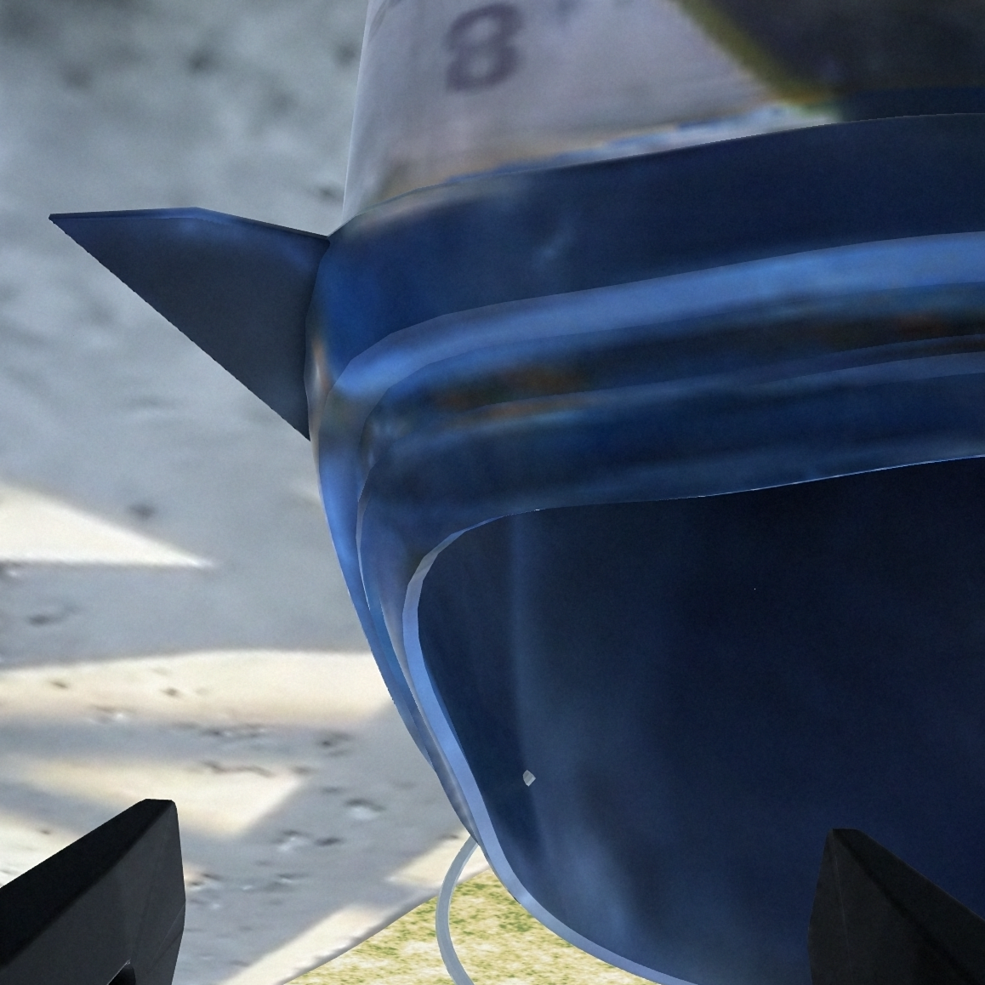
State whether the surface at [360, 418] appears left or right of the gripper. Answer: left
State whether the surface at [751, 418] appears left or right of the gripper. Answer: right
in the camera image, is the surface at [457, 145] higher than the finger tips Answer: Yes.
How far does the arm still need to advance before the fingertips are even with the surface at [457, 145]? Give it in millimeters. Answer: 80
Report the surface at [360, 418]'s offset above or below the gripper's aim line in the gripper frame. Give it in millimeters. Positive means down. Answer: -21
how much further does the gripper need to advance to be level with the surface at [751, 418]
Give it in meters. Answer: 0.037
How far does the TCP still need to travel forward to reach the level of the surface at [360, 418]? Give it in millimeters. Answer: 62
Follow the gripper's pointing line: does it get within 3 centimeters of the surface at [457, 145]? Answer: No.
